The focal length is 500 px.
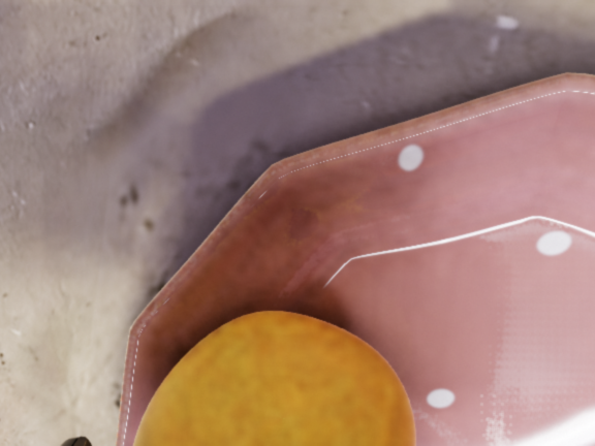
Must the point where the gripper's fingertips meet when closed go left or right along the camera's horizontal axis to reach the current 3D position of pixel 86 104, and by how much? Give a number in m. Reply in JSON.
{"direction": "left", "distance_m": 0.044}

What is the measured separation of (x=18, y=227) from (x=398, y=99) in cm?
11.0

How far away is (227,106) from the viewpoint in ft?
0.389

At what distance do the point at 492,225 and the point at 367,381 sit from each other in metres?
0.042

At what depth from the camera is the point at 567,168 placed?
9.3 centimetres

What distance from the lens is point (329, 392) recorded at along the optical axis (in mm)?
90

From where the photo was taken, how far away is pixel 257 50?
4.49 inches

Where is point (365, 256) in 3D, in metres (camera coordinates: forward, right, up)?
(0.112, 0.015, -0.007)

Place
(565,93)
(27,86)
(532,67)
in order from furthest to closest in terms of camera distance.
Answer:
(27,86) → (532,67) → (565,93)

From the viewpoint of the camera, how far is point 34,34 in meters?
0.122

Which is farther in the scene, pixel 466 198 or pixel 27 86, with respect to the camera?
pixel 27 86

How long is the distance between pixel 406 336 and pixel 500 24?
2.72 inches

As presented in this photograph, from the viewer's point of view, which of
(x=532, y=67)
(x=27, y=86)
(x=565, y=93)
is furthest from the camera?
(x=27, y=86)

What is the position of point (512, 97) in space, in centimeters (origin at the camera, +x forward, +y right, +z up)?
(8.4, 3.5, 2.1)

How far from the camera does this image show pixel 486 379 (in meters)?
0.113

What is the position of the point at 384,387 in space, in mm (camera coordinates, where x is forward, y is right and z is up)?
(93, 16, -30)

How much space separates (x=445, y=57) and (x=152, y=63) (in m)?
0.068

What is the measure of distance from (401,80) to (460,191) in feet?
0.098

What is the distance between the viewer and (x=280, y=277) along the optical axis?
109 mm

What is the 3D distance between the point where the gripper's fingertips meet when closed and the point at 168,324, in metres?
0.035

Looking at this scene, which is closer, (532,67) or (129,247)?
(532,67)

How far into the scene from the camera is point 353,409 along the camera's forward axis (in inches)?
3.50

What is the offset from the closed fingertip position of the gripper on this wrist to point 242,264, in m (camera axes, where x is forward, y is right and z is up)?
(0.008, -0.001, 0.040)

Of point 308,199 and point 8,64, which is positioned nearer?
point 308,199

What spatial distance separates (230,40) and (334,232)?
0.051 metres

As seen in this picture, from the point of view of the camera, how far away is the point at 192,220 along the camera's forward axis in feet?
0.419
